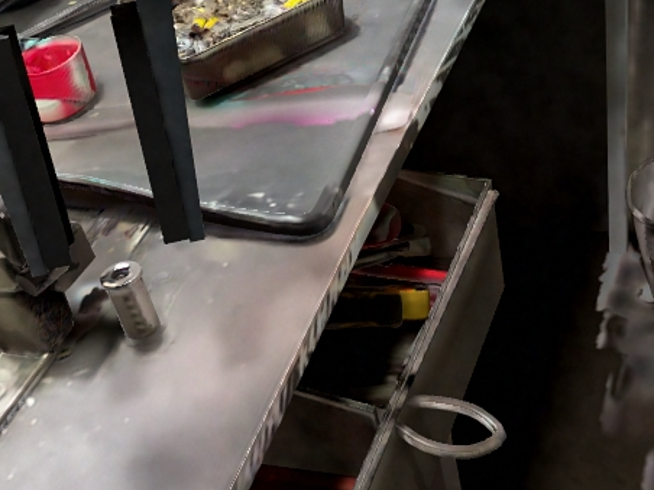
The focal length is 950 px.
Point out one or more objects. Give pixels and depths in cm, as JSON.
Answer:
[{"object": "dark grey metal fixture", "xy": [12, 310], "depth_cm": 33.9}, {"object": "small silver cylinder", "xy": [139, 318], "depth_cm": 34.8}]

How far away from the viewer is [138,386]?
13.23 inches

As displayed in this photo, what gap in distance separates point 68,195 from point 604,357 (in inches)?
51.80

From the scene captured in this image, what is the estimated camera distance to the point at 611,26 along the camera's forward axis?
1499 mm

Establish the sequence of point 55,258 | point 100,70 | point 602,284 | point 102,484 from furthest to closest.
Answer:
point 602,284 > point 100,70 > point 102,484 > point 55,258

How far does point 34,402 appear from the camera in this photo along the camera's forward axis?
340mm

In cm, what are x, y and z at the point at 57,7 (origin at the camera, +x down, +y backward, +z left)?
(-15.3, -61.0, 17.4)

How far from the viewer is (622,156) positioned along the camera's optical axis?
164.7cm

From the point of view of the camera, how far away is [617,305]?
1687 millimetres

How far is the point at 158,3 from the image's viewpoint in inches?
9.87

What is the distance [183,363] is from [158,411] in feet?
0.07

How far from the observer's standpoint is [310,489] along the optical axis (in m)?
0.42

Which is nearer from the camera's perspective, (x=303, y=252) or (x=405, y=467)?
(x=303, y=252)

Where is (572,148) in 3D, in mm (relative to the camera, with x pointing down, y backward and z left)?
(-174, -1740, -441)

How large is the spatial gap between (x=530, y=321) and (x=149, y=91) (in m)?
1.51

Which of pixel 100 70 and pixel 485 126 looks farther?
pixel 485 126

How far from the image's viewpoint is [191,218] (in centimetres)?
27.6

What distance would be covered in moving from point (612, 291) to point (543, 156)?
0.900 feet
